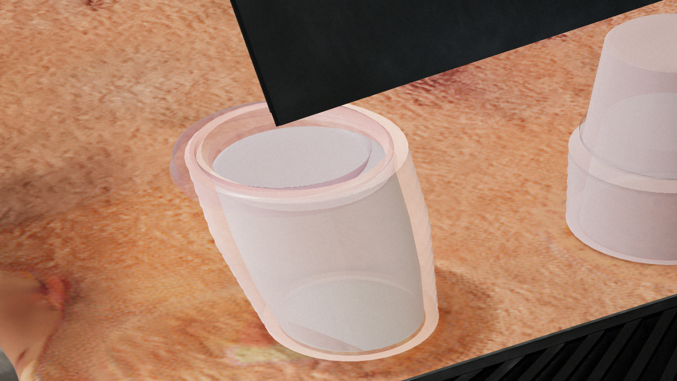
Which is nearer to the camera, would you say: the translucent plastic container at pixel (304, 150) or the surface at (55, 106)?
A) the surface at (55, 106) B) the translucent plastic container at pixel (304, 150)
B
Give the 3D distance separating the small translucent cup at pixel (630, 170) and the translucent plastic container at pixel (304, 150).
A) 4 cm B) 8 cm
B
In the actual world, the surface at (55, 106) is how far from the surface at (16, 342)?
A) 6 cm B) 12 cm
B
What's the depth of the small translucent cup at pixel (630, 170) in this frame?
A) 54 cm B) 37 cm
A
